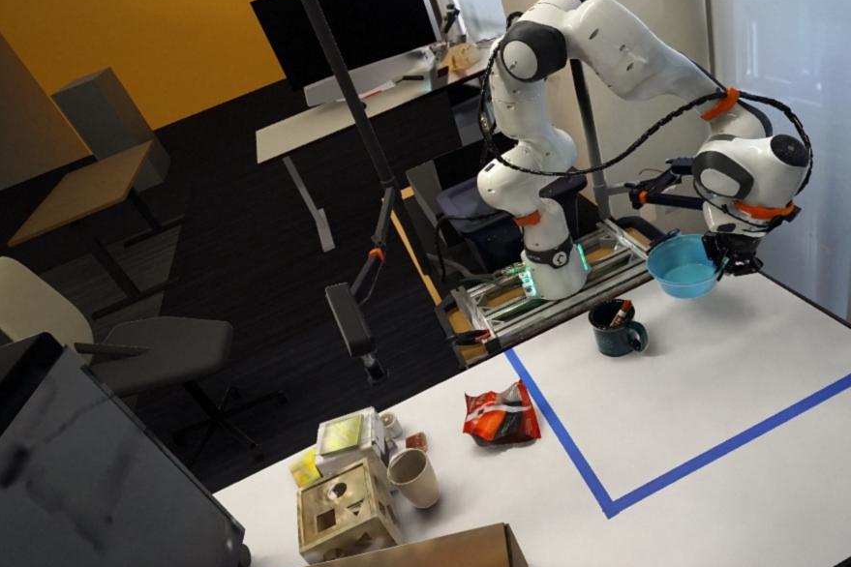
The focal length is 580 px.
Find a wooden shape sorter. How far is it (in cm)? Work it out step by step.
Location: (314, 510)
Opposite edges: (305, 519), (367, 489)
Size in pixels = √((367 - 305)² + (519 - 489)²) = 69 px
Real size ≈ 11.9 cm
Distance from the camera = focal length · real size / size in pixels = 580 · 11.9 / 69 = 100.0 cm
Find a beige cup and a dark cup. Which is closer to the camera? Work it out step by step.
Beige cup: pixel (402, 471), depth ≈ 113.6 cm
Dark cup: pixel (623, 335), depth ≈ 126.6 cm
Compare the depths: 113.6 < 126.6
Closer to the camera: beige cup
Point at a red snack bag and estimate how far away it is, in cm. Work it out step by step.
Location: (502, 409)
Opposite edges: (463, 425), (533, 408)
Size in pixels = √((533 - 463)² + (425 - 408)²) = 72 px
Real size ≈ 14.9 cm
Distance from the camera = focal length · real size / size in pixels = 580 · 14.9 / 72 = 120.0 cm
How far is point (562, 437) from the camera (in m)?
1.171
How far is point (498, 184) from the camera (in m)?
1.239
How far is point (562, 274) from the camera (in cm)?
142.7
